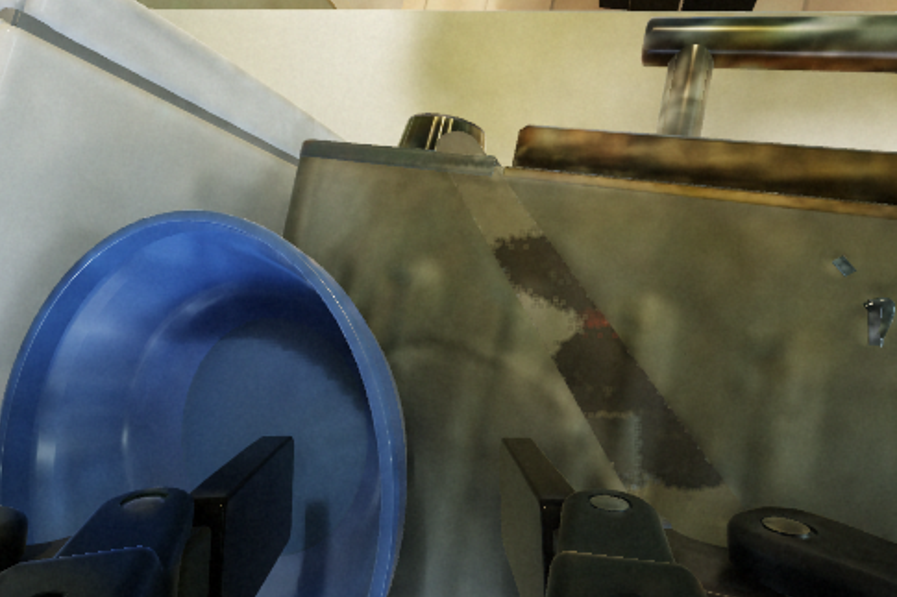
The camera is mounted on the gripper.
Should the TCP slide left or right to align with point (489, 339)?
Right.
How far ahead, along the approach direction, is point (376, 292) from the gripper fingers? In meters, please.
0.026 meters.
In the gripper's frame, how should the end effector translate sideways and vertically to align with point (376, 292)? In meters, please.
Left: 0.007 meters; up: 0.044 meters.
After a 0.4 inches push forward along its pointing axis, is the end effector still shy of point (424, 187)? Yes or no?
Yes.
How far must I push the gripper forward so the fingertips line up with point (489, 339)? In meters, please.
0.015 meters.
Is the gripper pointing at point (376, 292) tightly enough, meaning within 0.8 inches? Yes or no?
No.
